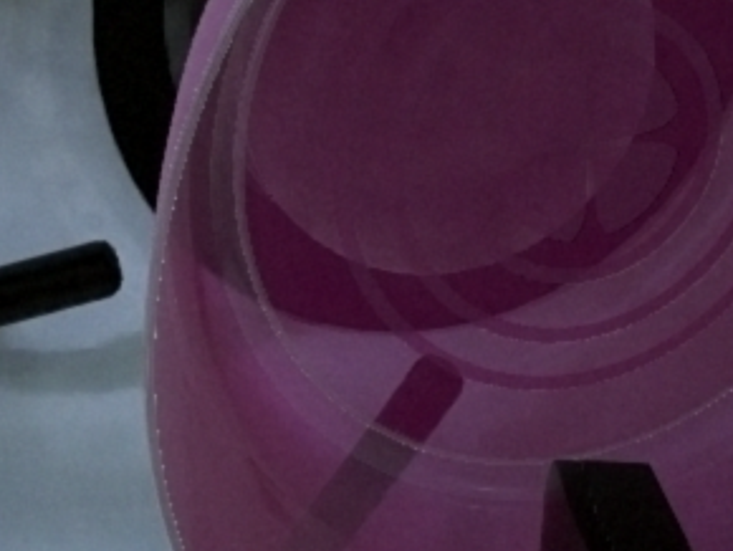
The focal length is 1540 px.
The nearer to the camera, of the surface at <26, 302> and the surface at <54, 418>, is the surface at <26, 302>.
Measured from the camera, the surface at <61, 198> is twenty-two centimetres away.
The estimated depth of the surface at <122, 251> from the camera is twenty-two centimetres.
